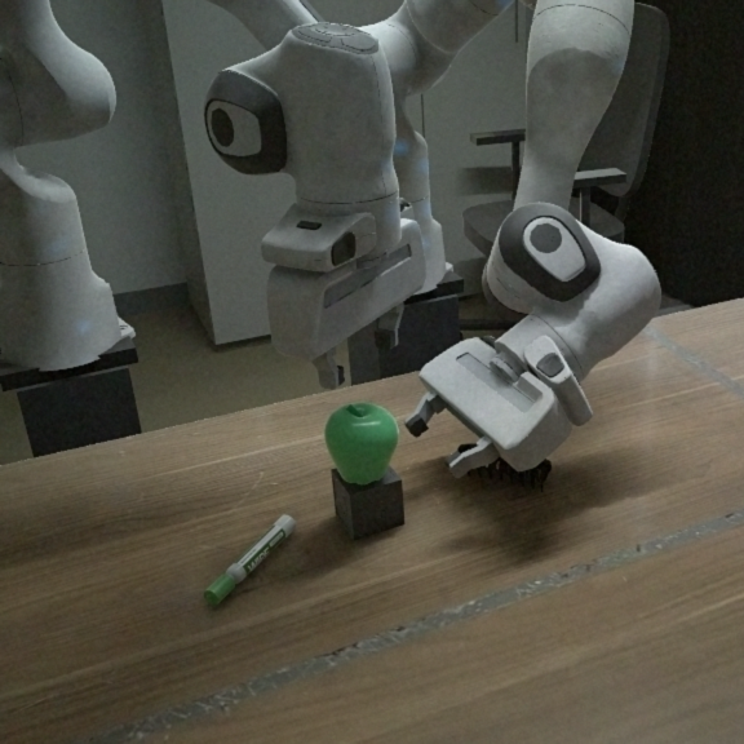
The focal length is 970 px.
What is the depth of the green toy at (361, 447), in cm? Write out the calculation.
Actual size ≈ 7.8 cm
Endpoints: (361, 403), (361, 484)
Apparent size = 484 - 403 = 81 px
Depth = focal length × actual size / apparent size = 970 × 7.8 / 81 = 93.4 cm
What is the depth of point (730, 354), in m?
1.320
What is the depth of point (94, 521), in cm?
99.1
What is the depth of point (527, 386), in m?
0.941
